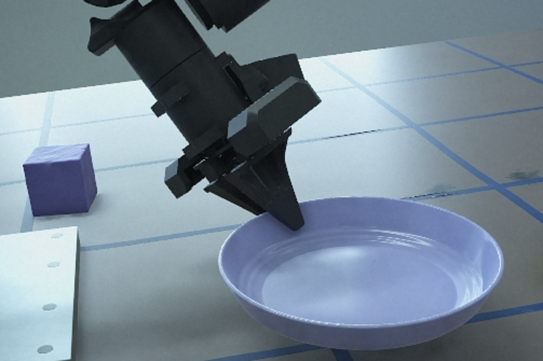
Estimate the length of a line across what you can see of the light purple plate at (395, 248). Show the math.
Physical size ~ 19.3 cm
Edge pixels: (220, 273), (502, 273)
Size in pixels = 502 - 220 = 282 px
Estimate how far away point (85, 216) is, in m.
0.884
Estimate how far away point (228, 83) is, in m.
0.637
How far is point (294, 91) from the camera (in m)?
0.580
